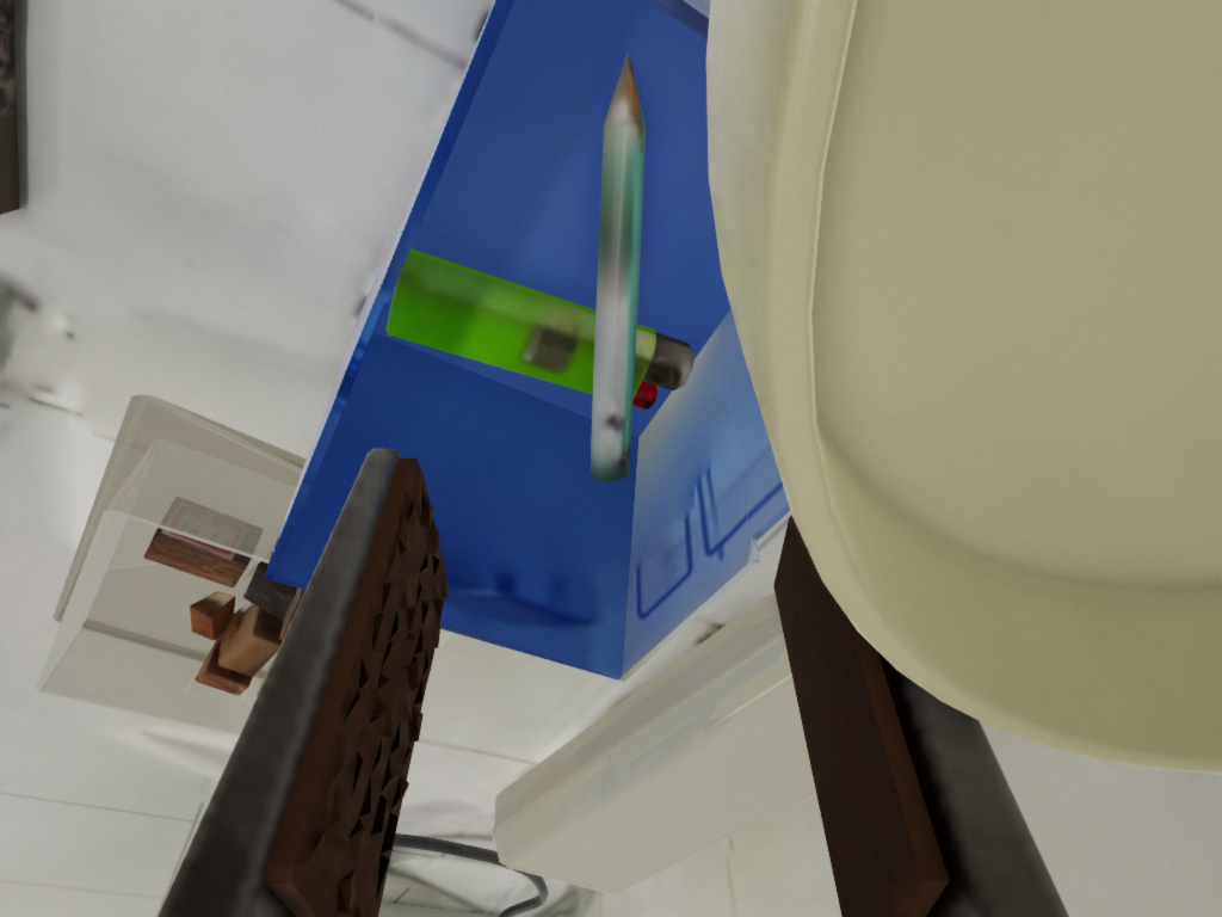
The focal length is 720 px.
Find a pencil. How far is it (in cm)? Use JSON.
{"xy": [609, 457], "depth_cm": 19.9}
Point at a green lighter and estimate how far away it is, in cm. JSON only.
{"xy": [514, 325], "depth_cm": 19.0}
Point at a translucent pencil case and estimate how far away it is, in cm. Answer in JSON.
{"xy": [596, 826], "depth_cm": 36.1}
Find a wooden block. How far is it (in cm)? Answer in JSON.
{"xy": [214, 625], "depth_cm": 27.9}
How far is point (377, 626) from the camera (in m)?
0.07
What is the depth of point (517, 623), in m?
0.17
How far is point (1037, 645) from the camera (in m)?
0.05
